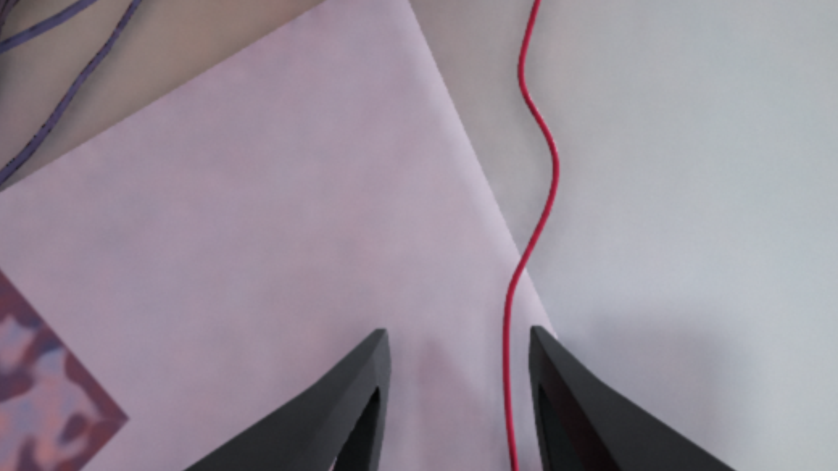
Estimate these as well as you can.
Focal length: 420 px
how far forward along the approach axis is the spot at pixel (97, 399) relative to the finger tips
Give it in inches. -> around 0.3 inches
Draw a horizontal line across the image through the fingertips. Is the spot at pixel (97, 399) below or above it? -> below
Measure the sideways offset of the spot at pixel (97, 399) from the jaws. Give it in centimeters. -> left: 11.4 centimeters
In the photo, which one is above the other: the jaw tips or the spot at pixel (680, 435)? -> the jaw tips
